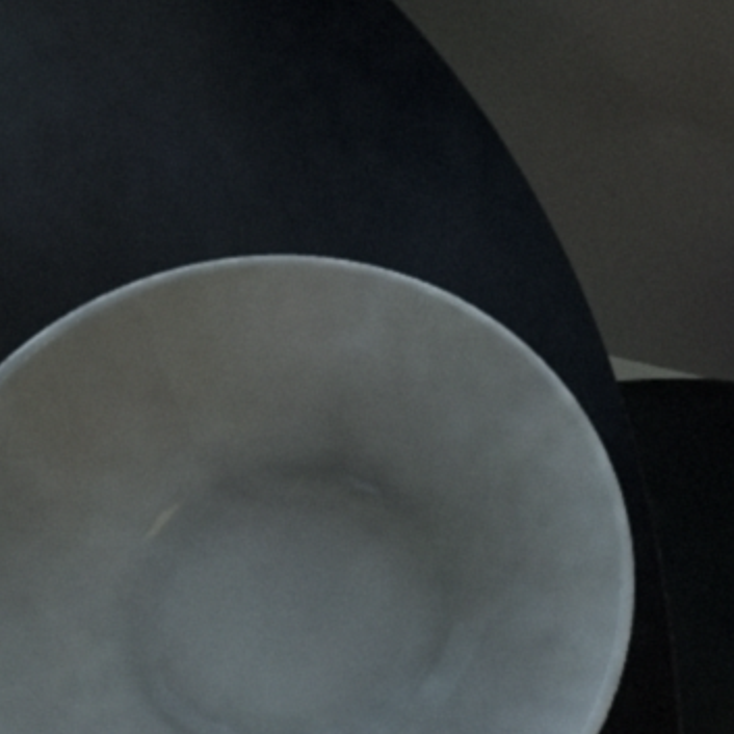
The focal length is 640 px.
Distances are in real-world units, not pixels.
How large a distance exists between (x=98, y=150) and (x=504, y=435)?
219 mm

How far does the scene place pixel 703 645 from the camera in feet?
1.55

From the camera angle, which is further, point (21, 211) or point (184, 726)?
point (21, 211)

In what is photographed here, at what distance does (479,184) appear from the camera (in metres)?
0.33

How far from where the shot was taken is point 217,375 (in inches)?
8.27

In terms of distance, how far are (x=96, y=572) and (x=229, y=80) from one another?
24.2cm

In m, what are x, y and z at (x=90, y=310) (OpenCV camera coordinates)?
(-0.065, -0.012, 0.174)

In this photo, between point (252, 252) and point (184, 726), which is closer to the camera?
point (184, 726)

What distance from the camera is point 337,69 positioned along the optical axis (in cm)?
35.6

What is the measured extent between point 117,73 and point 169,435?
0.656 feet

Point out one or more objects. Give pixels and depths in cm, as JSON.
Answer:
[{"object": "white bowl", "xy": [396, 537], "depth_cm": 22.0}]

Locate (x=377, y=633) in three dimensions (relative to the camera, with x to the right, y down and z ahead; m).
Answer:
(0.003, 0.088, 0.203)

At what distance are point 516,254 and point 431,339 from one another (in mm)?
129

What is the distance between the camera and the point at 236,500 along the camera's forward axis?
224 millimetres

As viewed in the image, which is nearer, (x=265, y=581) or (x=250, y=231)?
(x=265, y=581)

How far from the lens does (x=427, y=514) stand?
0.721 ft

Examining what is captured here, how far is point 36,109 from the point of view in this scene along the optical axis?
1.053 feet

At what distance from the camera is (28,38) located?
342mm
